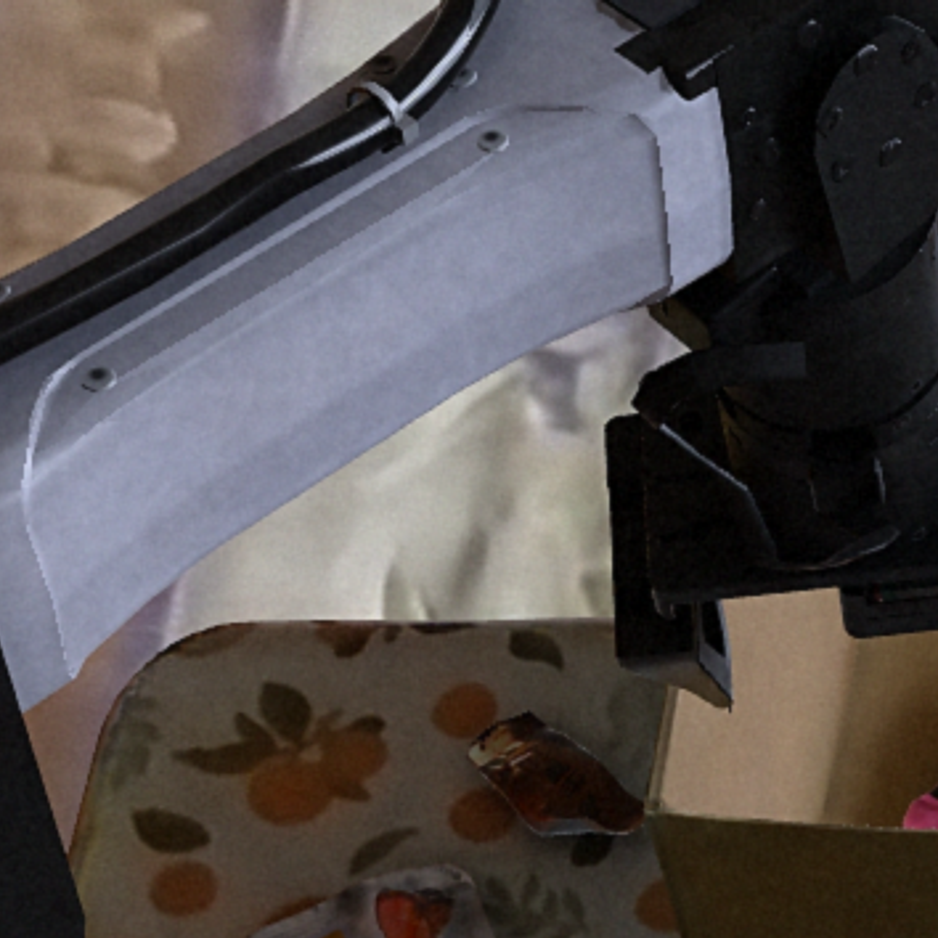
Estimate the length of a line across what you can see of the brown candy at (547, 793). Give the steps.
Physical span ≈ 2.9 cm
Edge pixels: (522, 819), (589, 752)
Span in the image = sqrt((589 - 522)^2 + (819 - 752)^2) = 95 px
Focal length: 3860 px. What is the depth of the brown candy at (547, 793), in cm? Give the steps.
Distance = focal length * physical span / span in the image = 3860 * 2.9 / 95 = 117.8 cm
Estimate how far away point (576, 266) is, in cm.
74.7
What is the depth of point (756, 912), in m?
1.063
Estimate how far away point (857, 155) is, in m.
0.772
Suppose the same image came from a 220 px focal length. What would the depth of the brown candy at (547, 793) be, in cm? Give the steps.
Distance = focal length * physical span / span in the image = 220 * 2.9 / 95 = 6.7 cm
